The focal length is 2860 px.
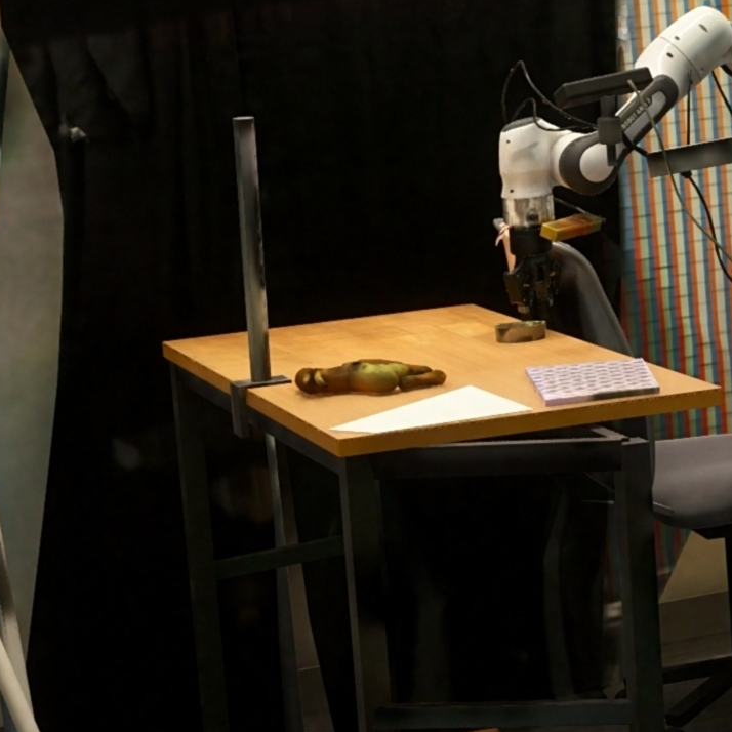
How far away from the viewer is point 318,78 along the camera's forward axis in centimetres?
555.8

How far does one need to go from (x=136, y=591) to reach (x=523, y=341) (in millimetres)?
1017

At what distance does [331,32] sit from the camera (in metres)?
5.558

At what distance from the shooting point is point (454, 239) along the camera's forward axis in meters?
5.698

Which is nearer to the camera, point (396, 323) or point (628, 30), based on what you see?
point (396, 323)

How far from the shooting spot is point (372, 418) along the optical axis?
4.288 m

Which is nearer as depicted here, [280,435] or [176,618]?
[280,435]

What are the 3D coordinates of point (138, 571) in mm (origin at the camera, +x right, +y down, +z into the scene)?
(-434, 392, 5469)

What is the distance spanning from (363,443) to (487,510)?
5.432 ft

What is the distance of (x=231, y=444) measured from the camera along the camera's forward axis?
5.556 meters

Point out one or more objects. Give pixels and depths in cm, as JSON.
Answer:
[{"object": "flat patterned slab", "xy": [626, 380], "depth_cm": 437.9}, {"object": "white paper", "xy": [414, 414], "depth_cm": 429.2}, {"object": "dark ring", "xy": [530, 334], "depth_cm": 491.6}, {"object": "brown toy", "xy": [375, 378], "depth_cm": 449.9}]

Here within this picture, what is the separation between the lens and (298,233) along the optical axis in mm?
5588

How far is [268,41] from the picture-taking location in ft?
18.110

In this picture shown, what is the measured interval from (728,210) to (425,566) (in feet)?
3.167

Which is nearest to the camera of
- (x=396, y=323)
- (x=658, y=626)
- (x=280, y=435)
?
(x=658, y=626)

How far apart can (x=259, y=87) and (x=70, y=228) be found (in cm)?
48.2

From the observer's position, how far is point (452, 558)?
5774mm

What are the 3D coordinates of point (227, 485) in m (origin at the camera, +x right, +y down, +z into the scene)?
(-0.270, 0.232, 5.557)
